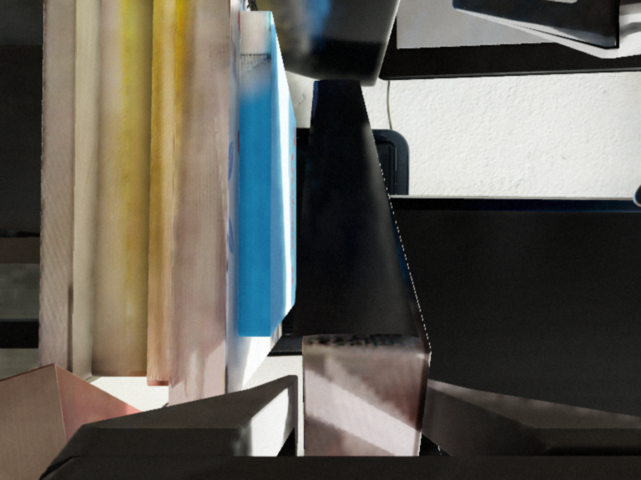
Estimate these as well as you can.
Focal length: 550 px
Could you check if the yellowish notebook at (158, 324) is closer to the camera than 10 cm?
no
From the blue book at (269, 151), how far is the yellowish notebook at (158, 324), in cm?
About 9.4 cm, straight-line.
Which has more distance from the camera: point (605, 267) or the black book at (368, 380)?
point (605, 267)
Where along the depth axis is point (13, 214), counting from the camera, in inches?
Its depth is about 22.9 in.
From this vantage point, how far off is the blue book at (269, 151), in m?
I'd estimate 0.259 m.
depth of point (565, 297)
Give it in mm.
Roughly 391 mm from the viewpoint.
